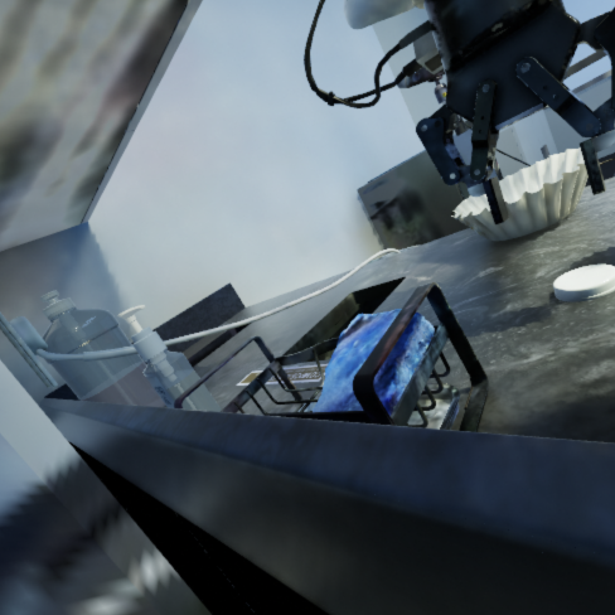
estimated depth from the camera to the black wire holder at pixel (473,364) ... 24.0 centimeters
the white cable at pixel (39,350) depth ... 42.5 centimeters
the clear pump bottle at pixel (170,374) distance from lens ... 37.2 centimeters
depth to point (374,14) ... 25.3 centimeters
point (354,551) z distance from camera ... 11.2 centimeters
